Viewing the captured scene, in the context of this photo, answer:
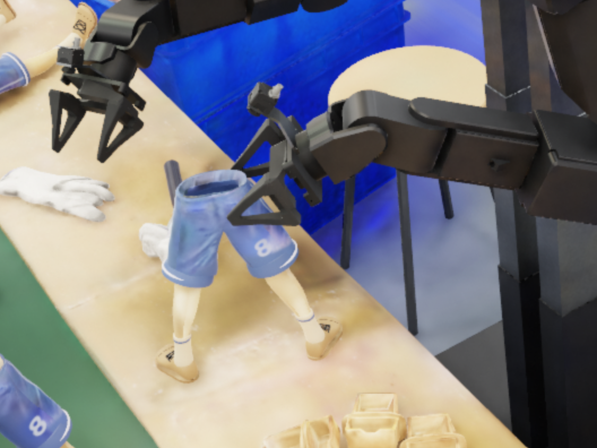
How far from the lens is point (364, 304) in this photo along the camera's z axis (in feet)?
6.257

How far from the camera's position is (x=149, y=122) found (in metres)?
2.311

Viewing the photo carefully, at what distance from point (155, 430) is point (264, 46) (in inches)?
49.68

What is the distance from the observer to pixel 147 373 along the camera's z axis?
1.862 meters

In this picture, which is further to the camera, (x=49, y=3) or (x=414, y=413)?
(x=49, y=3)

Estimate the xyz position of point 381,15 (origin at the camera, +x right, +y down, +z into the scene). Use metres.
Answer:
(0.170, -0.426, 3.077)

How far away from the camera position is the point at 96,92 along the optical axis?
77.14 inches

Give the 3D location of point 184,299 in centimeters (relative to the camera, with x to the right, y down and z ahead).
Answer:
(-13.3, 8.8, 176.4)

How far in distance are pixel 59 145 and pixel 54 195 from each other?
0.603 feet

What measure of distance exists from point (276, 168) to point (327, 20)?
1391mm

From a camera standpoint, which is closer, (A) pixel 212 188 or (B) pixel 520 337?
(A) pixel 212 188

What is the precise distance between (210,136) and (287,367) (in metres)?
1.113

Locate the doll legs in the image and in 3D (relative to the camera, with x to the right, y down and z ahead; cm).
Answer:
(184, 260), at (-13.0, 4.2, 172.8)

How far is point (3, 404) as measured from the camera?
5.015ft

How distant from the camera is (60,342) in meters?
1.950

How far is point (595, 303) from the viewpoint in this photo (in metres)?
2.047

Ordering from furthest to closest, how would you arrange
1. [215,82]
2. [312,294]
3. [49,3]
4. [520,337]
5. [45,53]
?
1. [215,82]
2. [49,3]
3. [45,53]
4. [520,337]
5. [312,294]

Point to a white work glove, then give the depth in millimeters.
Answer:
(27, 183), 2193 millimeters

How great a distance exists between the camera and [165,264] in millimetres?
1756
